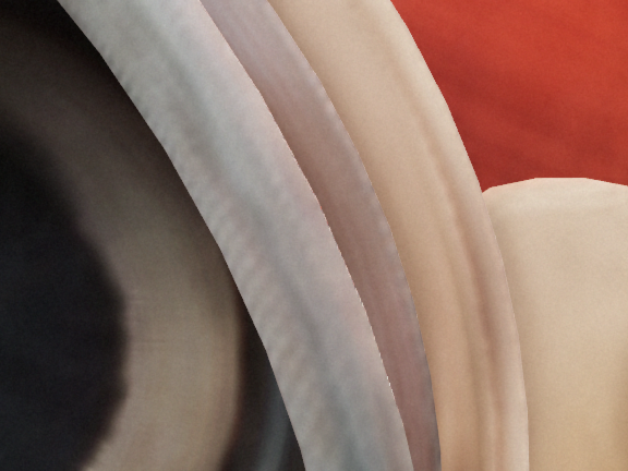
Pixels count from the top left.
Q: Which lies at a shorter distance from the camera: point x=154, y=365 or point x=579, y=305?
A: point x=579, y=305
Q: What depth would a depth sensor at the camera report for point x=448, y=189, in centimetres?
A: 13.9
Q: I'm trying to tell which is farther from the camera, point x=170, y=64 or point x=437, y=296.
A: point x=437, y=296
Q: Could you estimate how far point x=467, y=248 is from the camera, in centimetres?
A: 14.0
